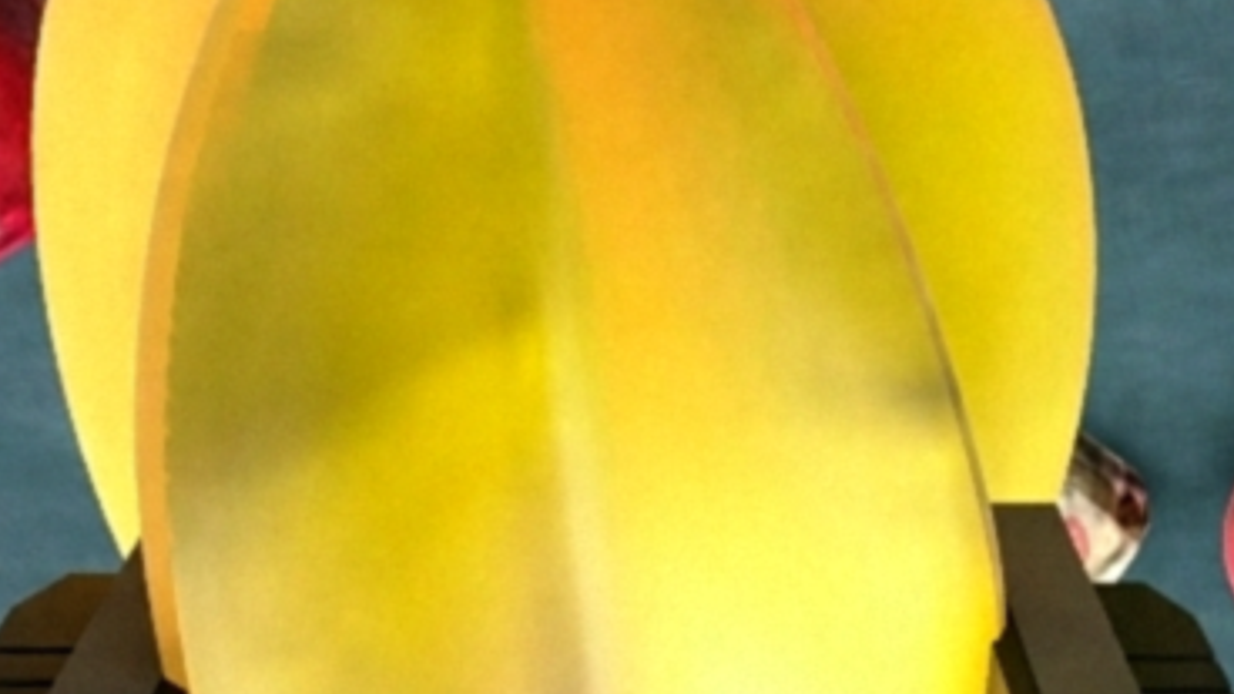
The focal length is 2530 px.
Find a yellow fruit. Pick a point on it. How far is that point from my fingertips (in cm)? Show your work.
Where the fingertips would meet: at (611, 686), depth ≈ 15.0 cm
Yellow fruit: at (625, 363), depth ≈ 13.3 cm
Forward = object depth - fingertip depth = 13.3 - 15.0 = -1.7 cm
Right of the fingertips ≈ 0.2 cm
Down from the fingertips ≈ -2.1 cm
Distance = sqrt(forward^2 + right^2 + down^2) = sqrt((-1.7)^2 + 0.2^2 + (-2.1)^2) = 2.7 cm
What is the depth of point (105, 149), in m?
0.150
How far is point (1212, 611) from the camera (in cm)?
75.5
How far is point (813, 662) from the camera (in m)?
0.134
